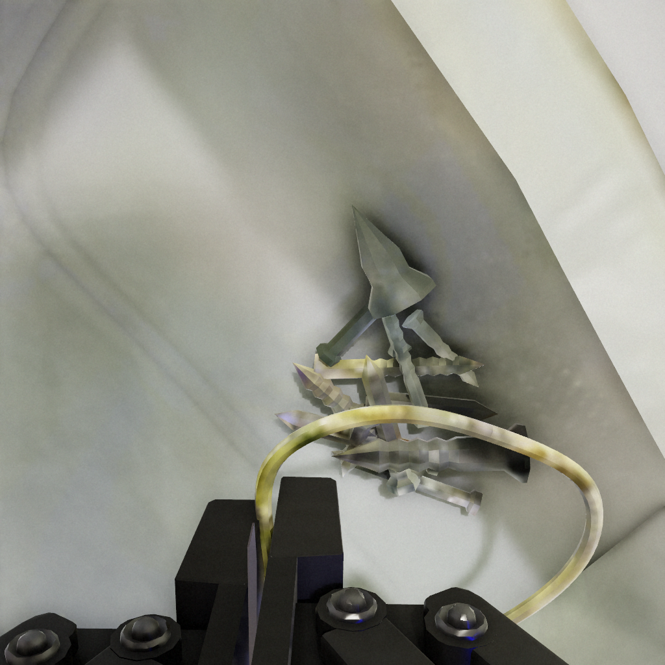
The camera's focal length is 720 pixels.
From the viewpoint of this photo, the curved hooked strip at [571, 471] is 8.7 centimeters away.
In this image, the depth of the spot at [193, 249] is roughly 12.4 centimeters.
The spot at [580, 415] has a depth from the camera of 12.5 centimeters.
Of the spot at [634, 496] and the spot at [258, 27], the one with the larger depth is the spot at [634, 496].
Relative to the camera, the spot at [347, 400] sits at a depth of 12.5 centimeters.
The distance between the lens and the spot at [44, 434] is 11.3 centimeters.
The camera is separated from the spot at [128, 282] by 12.9 centimeters.
